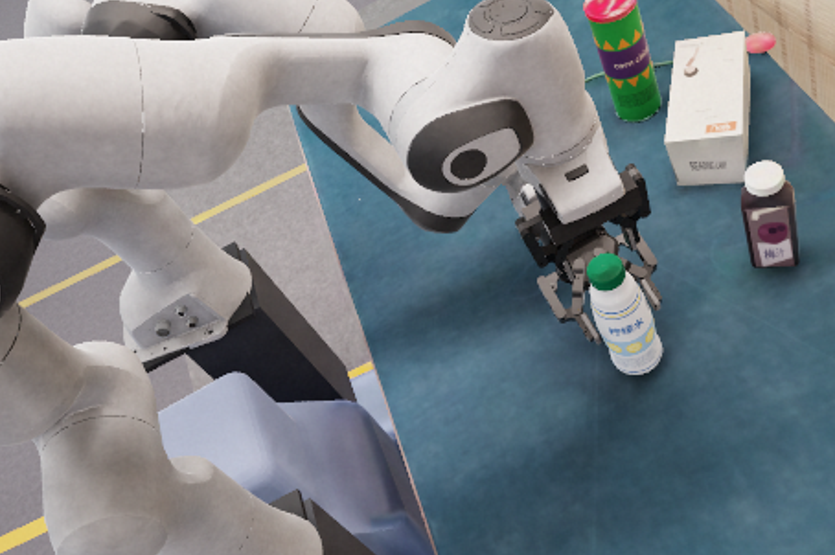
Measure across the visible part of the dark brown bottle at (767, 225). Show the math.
Physical span ≈ 6.2 cm
Edge pixels: (745, 228), (798, 222)
Span in the image = √((798 - 745)² + (228 - 222)²) = 53 px
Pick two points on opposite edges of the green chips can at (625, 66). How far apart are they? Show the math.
Physical span ≈ 7.0 cm
Edge pixels: (603, 73), (650, 60)
Span in the image = √((650 - 603)² + (73 - 60)²) = 49 px
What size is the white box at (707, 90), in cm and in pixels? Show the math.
Physical span ≈ 22.1 cm
Edge pixels: (704, 183), (710, 36)
Span in the image = √((710 - 704)² + (183 - 36)²) = 147 px
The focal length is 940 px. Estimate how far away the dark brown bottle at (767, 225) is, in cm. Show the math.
Depth = focal length · physical span / span in the image = 940 · 6.2 / 53 = 110.0 cm
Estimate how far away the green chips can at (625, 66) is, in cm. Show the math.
Depth = focal length · physical span / span in the image = 940 · 7.0 / 49 = 134.3 cm
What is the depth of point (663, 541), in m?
1.048
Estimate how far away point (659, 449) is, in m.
1.113
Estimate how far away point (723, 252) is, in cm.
124.8
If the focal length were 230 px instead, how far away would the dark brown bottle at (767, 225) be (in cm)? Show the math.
Depth = focal length · physical span / span in the image = 230 · 6.2 / 53 = 26.9 cm
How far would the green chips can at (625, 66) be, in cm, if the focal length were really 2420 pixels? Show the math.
Depth = focal length · physical span / span in the image = 2420 · 7.0 / 49 = 345.7 cm
